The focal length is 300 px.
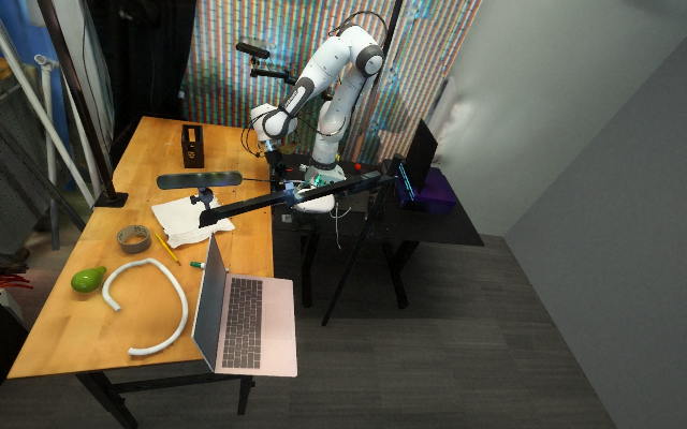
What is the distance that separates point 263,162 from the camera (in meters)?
1.48

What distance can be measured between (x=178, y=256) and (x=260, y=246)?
10.43 inches

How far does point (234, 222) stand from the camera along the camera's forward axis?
1.17 metres

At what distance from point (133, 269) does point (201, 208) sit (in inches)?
12.34

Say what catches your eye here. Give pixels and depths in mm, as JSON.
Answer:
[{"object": "tape roll", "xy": [123, 247], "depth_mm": 944}, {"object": "white cord", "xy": [119, 270], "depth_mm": 909}, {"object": "green fruit", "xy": [87, 285], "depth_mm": 822}, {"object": "laptop", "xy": [232, 334], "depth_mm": 861}]

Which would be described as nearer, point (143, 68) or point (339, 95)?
point (339, 95)

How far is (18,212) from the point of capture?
1518 millimetres

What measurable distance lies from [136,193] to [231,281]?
21.31 inches

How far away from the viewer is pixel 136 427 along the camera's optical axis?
1.33 m

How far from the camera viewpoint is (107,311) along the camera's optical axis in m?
0.83

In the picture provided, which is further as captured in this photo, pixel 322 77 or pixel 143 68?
pixel 143 68

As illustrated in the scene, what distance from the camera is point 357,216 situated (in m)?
1.54

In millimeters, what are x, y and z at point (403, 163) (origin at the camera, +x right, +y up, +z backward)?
(356, 305, -1819)

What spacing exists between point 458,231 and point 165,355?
1419mm

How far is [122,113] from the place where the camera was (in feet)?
5.23

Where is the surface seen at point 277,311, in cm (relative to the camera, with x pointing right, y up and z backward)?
(-20.5, -30.2, -94.7)

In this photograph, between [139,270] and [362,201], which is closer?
[139,270]

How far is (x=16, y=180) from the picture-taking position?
1486 millimetres
